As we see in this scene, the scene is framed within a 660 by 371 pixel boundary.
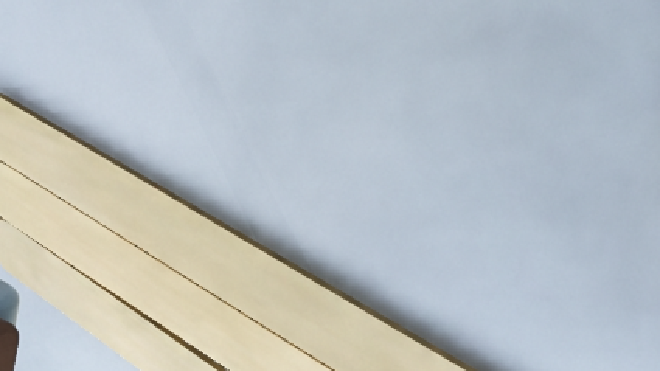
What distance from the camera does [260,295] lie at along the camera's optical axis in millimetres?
132

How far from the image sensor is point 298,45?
0.11 meters

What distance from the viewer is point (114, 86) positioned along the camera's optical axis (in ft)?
0.43

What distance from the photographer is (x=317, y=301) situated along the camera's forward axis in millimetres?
125

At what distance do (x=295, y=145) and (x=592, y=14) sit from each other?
5.3cm

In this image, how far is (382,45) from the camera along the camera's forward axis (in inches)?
3.99

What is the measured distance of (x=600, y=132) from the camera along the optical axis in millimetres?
91

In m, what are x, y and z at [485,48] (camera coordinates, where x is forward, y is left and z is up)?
(0.094, -0.022, 0.020)

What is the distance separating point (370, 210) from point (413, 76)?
0.085 feet

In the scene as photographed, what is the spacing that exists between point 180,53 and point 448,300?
0.215 ft

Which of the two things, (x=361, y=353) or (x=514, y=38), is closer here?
(x=514, y=38)

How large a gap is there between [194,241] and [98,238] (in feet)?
0.10

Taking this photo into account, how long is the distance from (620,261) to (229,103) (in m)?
0.07

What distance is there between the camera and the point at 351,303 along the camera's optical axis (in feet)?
0.40

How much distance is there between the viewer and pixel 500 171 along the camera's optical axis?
0.330 ft

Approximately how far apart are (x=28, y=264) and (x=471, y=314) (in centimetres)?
11.5

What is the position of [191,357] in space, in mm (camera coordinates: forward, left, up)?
(151, 31, -39)

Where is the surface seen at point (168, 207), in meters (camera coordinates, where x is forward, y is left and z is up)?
(0.135, 0.033, -0.004)

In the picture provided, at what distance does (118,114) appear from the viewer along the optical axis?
135 mm
